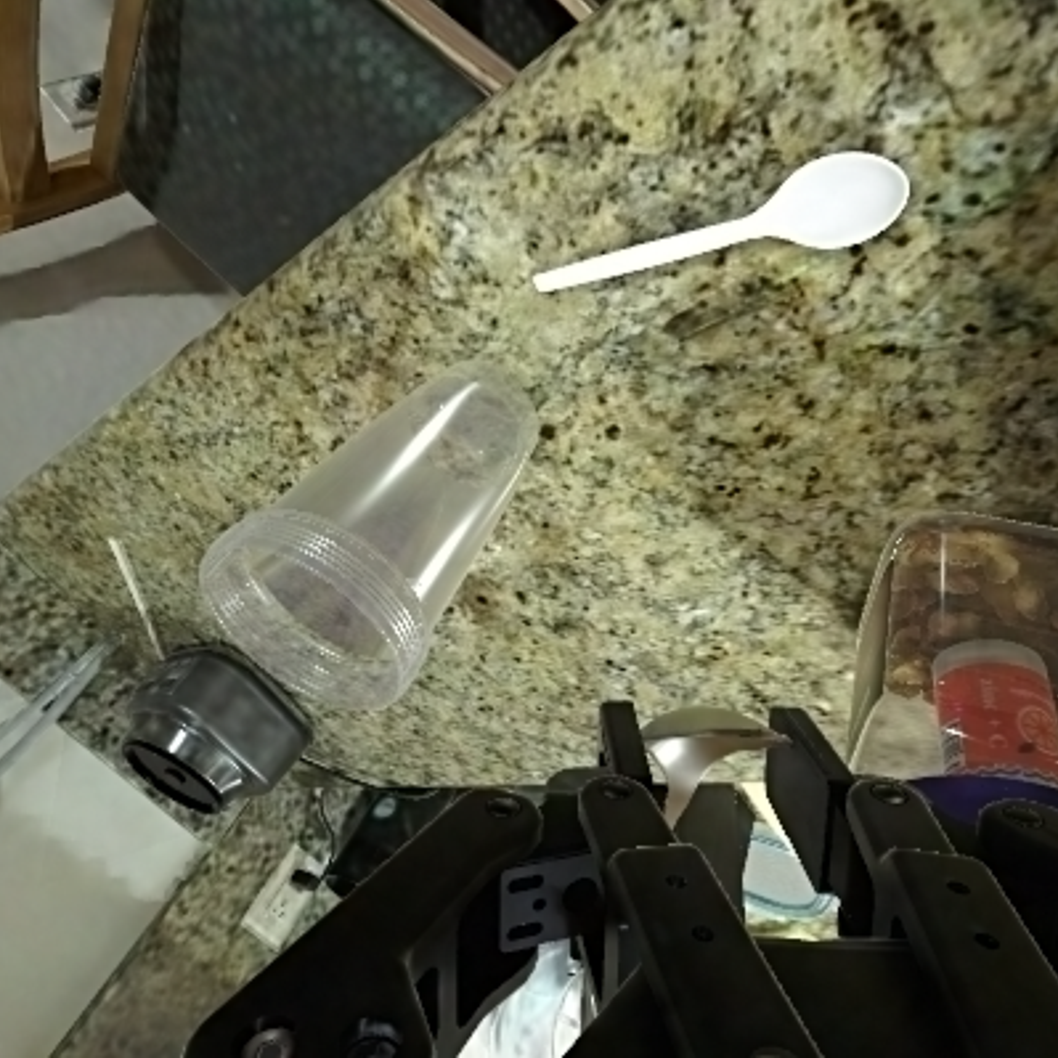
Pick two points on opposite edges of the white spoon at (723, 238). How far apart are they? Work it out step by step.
Real size ≈ 13.1 cm
Endpoints: (606, 278), (906, 178)
Size in pixels = √((906 - 606)² + (278 - 178)²) = 316 px
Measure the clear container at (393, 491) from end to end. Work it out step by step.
Real size ≈ 18.0 cm
Endpoints: (252, 659), (535, 447)
Size in pixels = √((535 - 252)² + (659 - 447)²) = 354 px
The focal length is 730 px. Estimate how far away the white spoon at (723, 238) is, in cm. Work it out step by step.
Distance = focal length × real size / size in pixels = 730 × 13.1 / 316 = 30.3 cm
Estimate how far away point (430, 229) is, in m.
0.380
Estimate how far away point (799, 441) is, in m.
0.377
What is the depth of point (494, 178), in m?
0.350
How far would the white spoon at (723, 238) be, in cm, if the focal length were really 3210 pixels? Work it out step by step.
Distance = focal length × real size / size in pixels = 3210 × 13.1 / 316 = 133.1 cm
